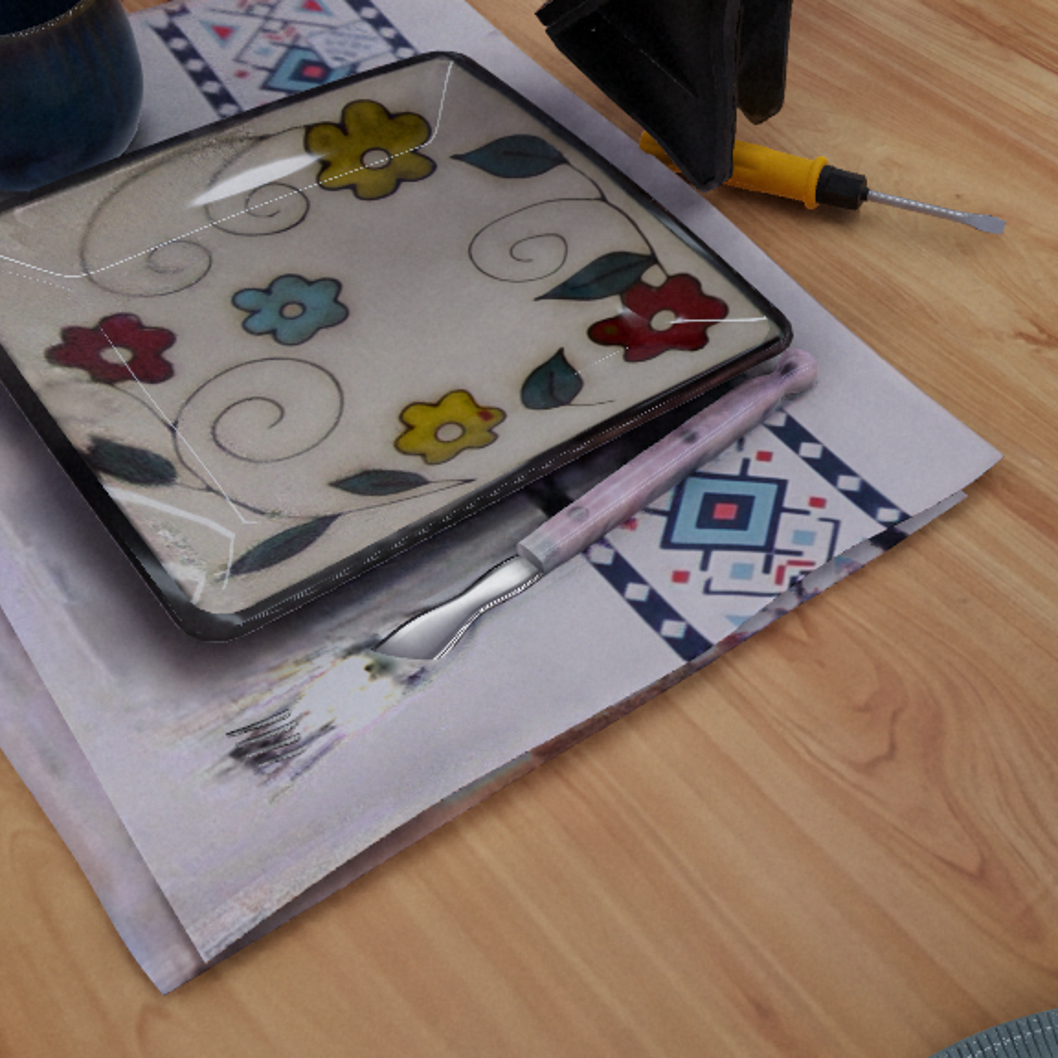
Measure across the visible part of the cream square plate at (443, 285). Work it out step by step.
True span ~ 21.6 cm
Edges: (52, 455), (610, 161)
Apparent span = sqrt((610 - 52)**2 + (455 - 161)**2) = 631 px
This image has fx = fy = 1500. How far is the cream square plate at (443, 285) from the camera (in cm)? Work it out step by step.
Distance from the camera = focal length * true span / apparent span = 1500 * 21.6 / 631 = 51.3 cm
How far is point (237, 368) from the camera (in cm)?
48.0
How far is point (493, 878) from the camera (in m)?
0.379
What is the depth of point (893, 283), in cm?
54.0
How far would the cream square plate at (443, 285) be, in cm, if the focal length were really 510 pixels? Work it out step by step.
Distance from the camera = focal length * true span / apparent span = 510 * 21.6 / 631 = 17.5 cm
